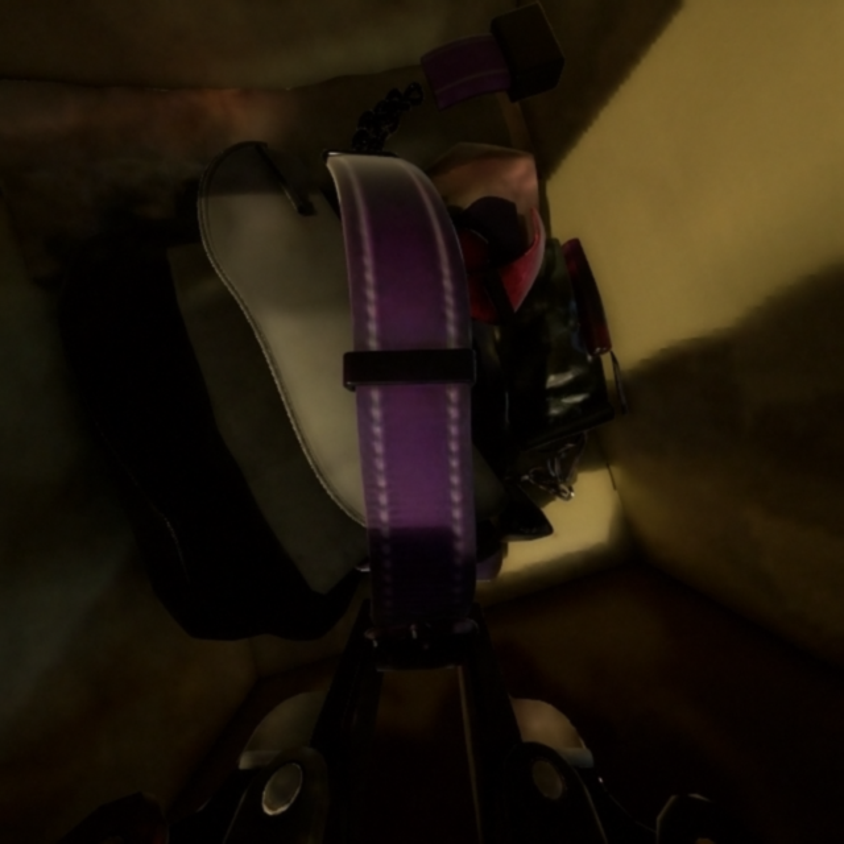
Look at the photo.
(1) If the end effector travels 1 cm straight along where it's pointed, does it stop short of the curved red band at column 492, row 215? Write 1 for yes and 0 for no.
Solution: 1
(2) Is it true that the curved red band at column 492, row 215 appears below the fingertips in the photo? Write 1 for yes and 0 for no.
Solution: 0.
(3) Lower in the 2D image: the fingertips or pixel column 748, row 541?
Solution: The fingertips.
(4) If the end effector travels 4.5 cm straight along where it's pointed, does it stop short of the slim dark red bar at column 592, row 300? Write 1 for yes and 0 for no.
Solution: 1
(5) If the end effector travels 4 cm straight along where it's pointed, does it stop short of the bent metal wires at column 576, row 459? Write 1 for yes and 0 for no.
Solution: 1
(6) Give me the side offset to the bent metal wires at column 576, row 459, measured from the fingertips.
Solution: Right: 99 mm.
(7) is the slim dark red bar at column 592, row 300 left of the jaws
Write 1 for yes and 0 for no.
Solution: 0
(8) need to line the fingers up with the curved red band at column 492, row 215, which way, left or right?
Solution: Right.
